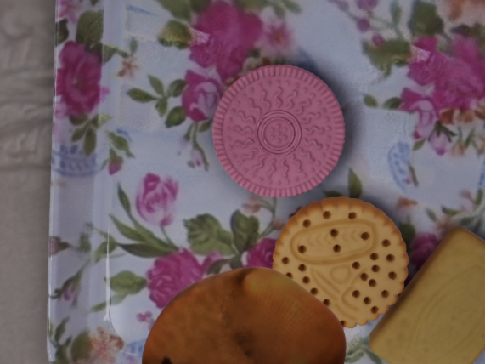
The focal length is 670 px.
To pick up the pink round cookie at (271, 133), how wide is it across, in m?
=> approximately 0.045 meters
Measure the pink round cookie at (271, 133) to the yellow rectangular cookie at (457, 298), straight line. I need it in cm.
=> approximately 8.9 centimeters
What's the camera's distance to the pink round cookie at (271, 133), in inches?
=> approximately 9.1 inches
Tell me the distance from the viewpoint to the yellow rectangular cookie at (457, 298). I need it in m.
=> approximately 0.240 meters
